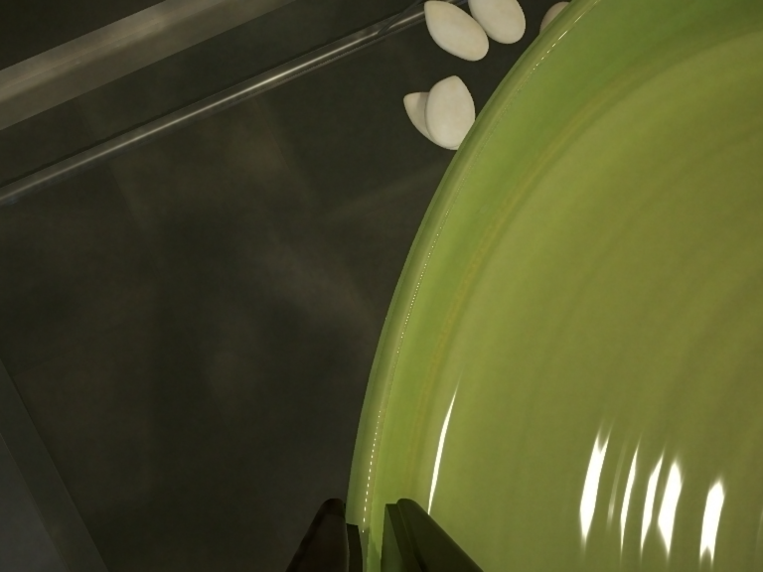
<question>Lateral offset direction of the seed seen at (446,121) relative to the TCP: left or right?
a) left
b) right</question>
<answer>b) right</answer>
<question>How far into the scene is the seed seen at (446,121), counting from the camera?
a) 0.489 m
b) 0.933 m
c) 0.256 m</question>
<answer>c) 0.256 m</answer>
